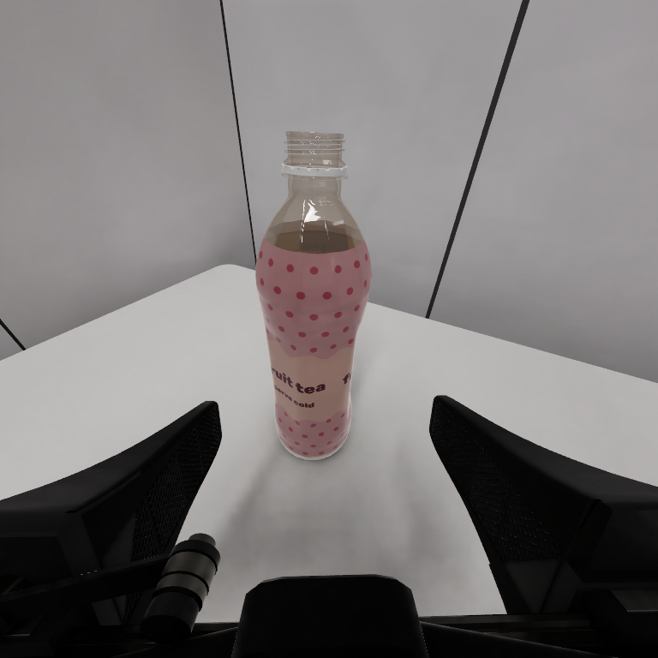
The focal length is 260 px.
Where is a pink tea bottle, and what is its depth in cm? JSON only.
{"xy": [331, 261], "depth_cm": 11.7}
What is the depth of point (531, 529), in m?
0.066
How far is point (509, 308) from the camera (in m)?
0.416
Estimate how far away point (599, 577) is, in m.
0.053
